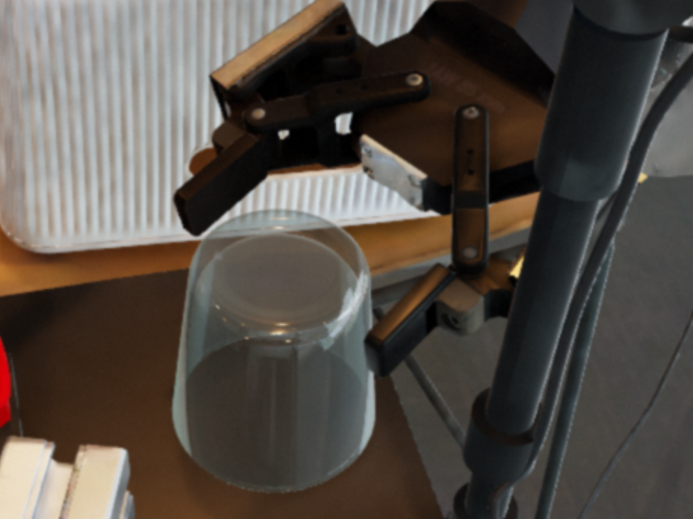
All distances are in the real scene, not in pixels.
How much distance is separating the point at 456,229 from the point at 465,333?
3.4 centimetres

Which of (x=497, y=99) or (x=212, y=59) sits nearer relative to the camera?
(x=497, y=99)

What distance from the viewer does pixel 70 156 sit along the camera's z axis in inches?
23.08

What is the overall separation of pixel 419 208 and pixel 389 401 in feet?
0.269

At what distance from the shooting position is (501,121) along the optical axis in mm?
416

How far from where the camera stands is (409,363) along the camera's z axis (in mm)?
1151

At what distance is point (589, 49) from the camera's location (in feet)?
0.831

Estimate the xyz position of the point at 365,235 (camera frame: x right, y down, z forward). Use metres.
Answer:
(0.011, -0.014, 0.693)

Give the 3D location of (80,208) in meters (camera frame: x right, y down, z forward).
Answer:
(-0.136, -0.026, 0.607)

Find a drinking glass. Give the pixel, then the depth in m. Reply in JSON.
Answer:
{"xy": [292, 344], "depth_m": 0.379}

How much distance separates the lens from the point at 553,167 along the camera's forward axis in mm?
278

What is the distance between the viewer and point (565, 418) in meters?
0.905

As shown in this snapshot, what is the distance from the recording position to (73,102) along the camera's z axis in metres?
0.562

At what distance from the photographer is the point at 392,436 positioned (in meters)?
0.447

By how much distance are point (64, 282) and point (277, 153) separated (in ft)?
0.742

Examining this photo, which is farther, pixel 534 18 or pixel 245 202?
pixel 245 202

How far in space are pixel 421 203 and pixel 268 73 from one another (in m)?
0.077

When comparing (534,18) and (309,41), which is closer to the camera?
(534,18)
